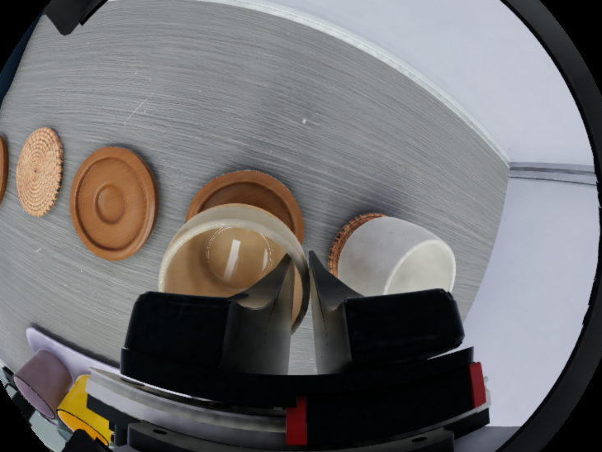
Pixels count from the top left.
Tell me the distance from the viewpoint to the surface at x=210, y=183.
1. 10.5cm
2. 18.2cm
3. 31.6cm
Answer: 2
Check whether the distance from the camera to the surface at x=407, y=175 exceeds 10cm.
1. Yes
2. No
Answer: 1
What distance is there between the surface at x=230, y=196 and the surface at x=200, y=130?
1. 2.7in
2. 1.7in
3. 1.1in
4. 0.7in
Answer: 1
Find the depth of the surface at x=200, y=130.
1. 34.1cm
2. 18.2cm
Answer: 2
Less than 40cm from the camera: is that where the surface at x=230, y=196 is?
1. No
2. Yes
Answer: 2
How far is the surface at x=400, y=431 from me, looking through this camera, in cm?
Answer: 2.0cm
